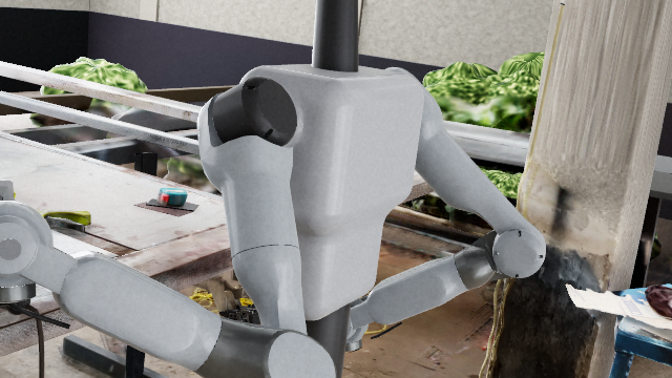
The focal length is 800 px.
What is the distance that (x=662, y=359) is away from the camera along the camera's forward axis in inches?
82.19

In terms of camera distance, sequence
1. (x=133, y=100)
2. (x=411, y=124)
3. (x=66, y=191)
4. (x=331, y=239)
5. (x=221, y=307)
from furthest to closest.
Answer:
(x=133, y=100)
(x=66, y=191)
(x=221, y=307)
(x=411, y=124)
(x=331, y=239)

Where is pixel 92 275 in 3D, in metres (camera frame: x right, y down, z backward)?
(-0.255, 0.091, -0.837)

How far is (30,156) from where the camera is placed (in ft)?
6.995

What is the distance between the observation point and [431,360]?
11.186ft

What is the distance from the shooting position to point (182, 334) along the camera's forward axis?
2.875 ft

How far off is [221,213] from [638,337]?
1.159 m

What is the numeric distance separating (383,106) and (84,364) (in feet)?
7.310

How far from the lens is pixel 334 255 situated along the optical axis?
1215 millimetres

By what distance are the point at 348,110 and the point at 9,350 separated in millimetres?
606

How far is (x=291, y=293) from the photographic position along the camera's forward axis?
100.4 centimetres

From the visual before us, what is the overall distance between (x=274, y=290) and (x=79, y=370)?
2.260 m

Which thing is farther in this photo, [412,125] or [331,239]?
[412,125]

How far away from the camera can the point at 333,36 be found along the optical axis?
1.219 metres

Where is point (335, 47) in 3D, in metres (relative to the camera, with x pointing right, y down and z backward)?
(-0.001, -0.216, -1.219)

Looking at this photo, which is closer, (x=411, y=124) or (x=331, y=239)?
(x=331, y=239)

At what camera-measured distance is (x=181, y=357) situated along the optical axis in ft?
2.899
